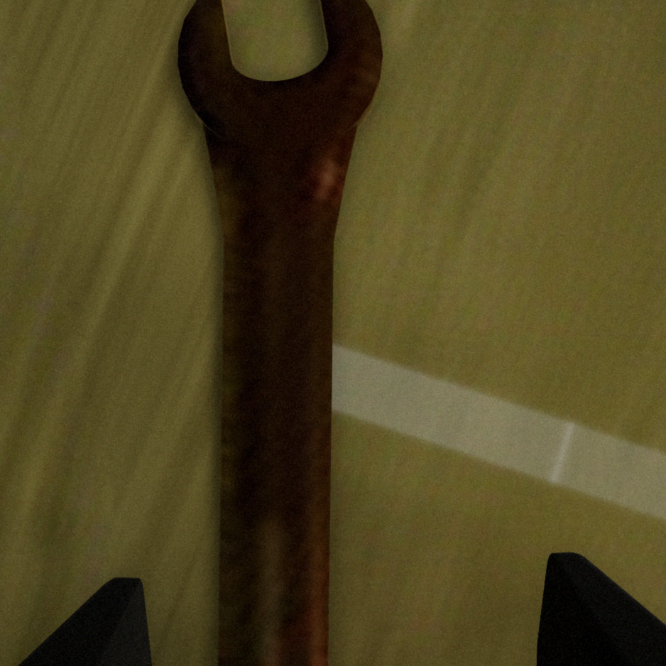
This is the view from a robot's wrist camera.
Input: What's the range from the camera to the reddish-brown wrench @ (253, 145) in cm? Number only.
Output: 13.8
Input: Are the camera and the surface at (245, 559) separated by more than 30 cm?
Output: No.
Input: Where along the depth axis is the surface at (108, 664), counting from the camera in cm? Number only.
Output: 8.6
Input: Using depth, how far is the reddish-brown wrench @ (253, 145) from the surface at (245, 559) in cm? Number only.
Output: 5.4
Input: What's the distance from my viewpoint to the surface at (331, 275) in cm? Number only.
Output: 13.9
